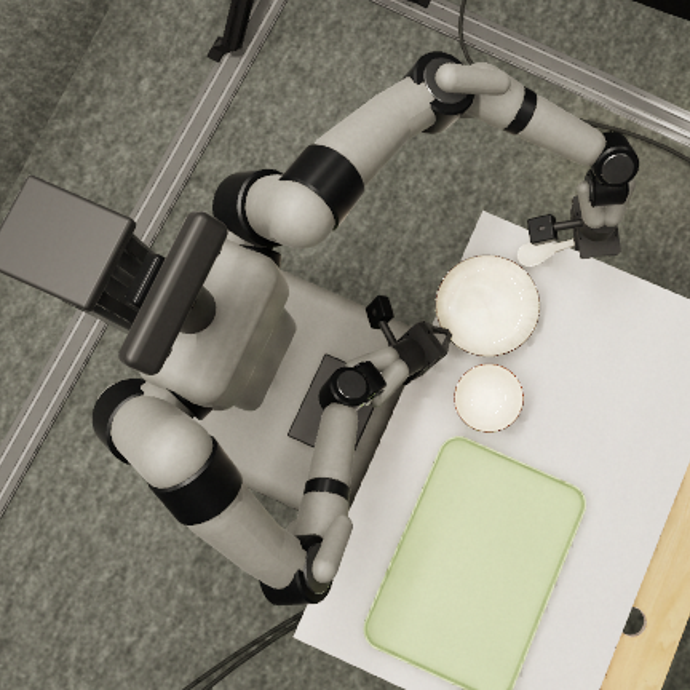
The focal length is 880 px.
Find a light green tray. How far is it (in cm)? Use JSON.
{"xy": [471, 540], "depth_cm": 148.7}
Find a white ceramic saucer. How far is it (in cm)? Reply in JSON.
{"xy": [508, 302], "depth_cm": 154.2}
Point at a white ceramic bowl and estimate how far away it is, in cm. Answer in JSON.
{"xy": [476, 396], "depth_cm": 151.9}
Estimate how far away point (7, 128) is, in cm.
223.2
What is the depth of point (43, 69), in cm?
225.8
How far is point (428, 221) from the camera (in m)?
2.209
